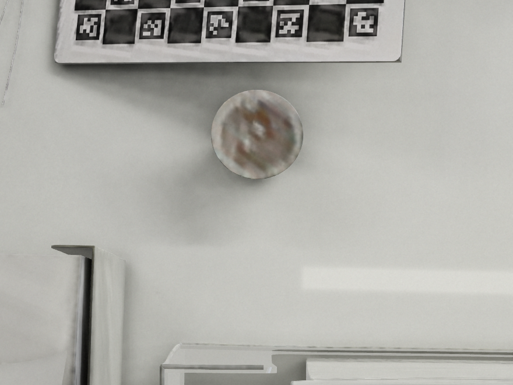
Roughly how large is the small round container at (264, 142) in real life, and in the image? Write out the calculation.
Actual size ~ 4.9 cm
Edge pixels: (211, 134), (302, 134)
Size in pixels = 302 - 211 = 91 px
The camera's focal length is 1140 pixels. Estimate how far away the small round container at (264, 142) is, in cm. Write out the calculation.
Distance from the camera = focal length * actual size / size in pixels = 1140 * 4.9 / 91 = 61.4 cm
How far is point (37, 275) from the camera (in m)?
0.53
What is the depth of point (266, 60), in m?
0.60
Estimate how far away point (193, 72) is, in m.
0.65
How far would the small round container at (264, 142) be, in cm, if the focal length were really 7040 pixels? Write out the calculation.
Distance from the camera = focal length * actual size / size in pixels = 7040 * 4.9 / 91 = 379.1 cm
